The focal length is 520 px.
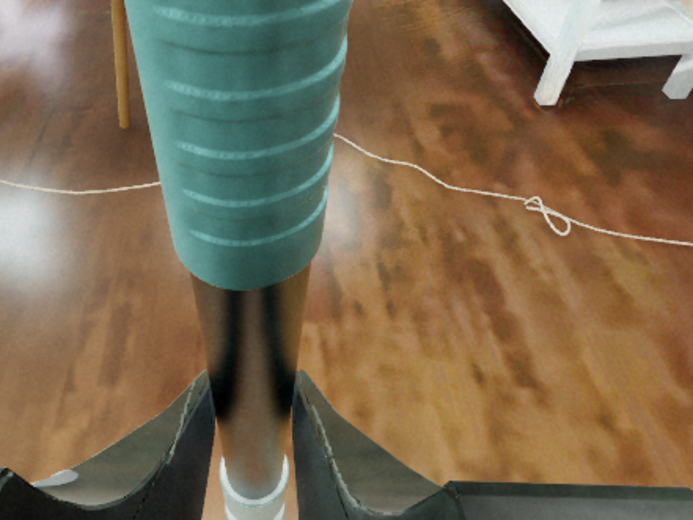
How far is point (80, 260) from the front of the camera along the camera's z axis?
4.096 feet

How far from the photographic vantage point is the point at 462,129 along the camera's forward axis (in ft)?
5.632

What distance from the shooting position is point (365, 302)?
1248 mm

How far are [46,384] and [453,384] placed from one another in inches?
33.78

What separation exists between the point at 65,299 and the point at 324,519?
4.184 ft

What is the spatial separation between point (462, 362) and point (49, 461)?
0.861 meters

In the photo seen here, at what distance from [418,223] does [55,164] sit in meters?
1.093

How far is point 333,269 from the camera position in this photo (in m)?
1.303

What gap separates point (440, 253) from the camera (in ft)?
4.486

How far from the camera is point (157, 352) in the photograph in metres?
1.106

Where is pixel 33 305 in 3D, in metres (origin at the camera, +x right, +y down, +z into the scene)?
(-0.748, 0.109, 1.149)

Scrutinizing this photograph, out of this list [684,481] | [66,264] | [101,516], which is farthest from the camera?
[66,264]

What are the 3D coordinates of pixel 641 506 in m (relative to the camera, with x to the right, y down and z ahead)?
(0.019, 0.016, 0.037)

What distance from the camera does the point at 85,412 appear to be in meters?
1.003

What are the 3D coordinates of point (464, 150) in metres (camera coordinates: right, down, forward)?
(0.346, -0.338, 1.649)

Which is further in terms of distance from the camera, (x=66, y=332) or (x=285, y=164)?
(x=66, y=332)

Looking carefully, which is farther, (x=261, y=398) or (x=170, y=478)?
(x=261, y=398)

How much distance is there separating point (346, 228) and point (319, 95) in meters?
1.343

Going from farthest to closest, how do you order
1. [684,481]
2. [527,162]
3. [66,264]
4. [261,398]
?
[527,162]
[66,264]
[684,481]
[261,398]

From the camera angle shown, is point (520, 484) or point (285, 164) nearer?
point (520, 484)

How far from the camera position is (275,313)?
87 mm

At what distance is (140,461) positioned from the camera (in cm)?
8.0
